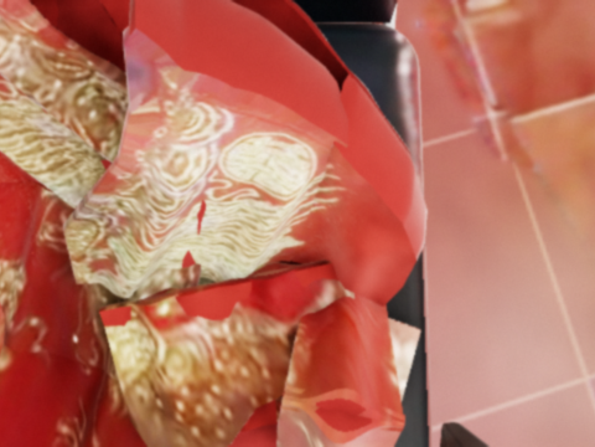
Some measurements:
<question>Length of the straight line joining the point at [285, 420] and the point at [428, 406]? Answer in centimeters.</question>
<answer>14.0</answer>
<question>Length of the straight line joining the point at [279, 25] and the point at [205, 420]? Answer in centimeters.</question>
<answer>24.8</answer>
<question>Length of the straight line joining the point at [288, 217] and the point at [306, 237]? Answer in centimeters.</question>
<answer>3.4</answer>
